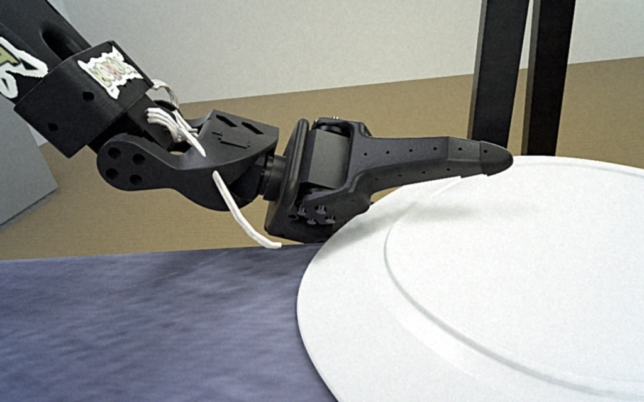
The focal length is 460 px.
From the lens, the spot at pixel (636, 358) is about 4.7 inches away.
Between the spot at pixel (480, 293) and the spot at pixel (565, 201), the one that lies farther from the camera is the spot at pixel (565, 201).
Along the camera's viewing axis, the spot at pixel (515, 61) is 11.7 inches out.
